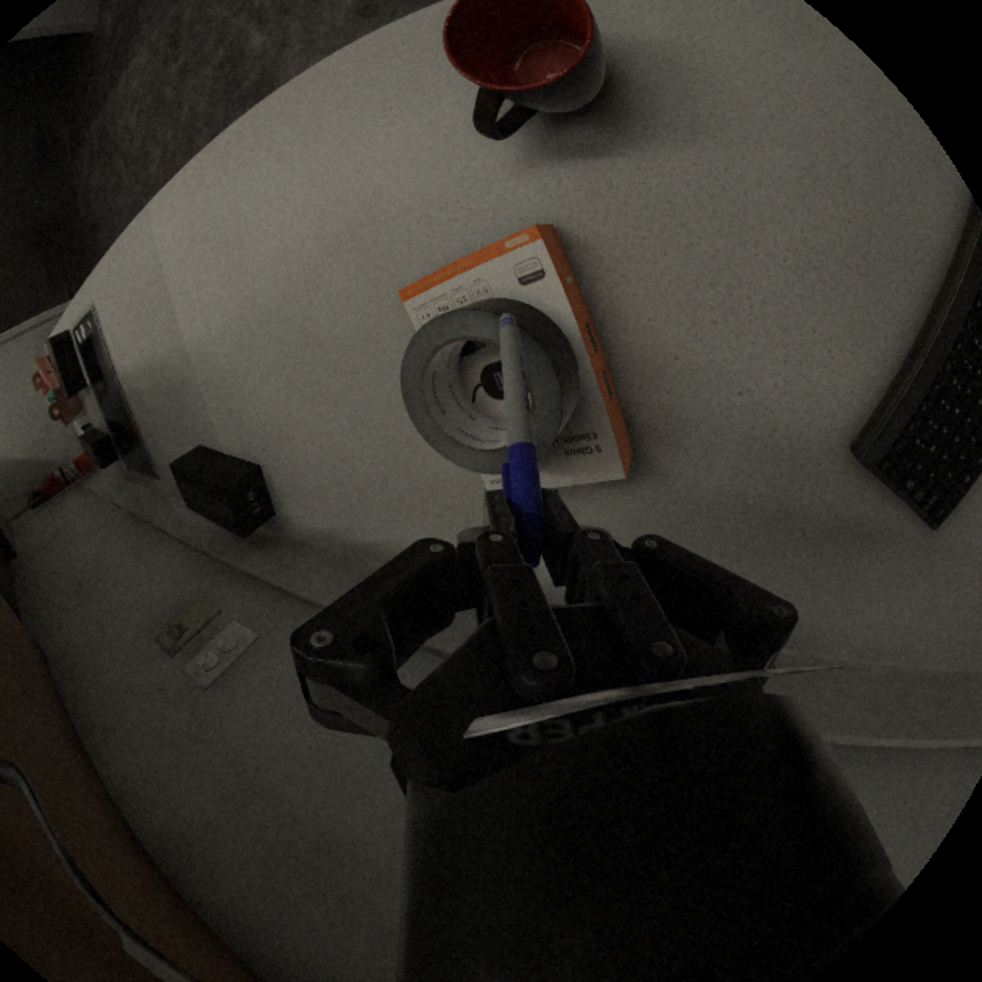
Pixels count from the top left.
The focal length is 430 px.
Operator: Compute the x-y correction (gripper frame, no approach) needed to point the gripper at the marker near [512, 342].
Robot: 0.1 cm right, then 6.7 cm up
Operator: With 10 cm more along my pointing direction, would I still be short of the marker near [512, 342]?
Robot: no
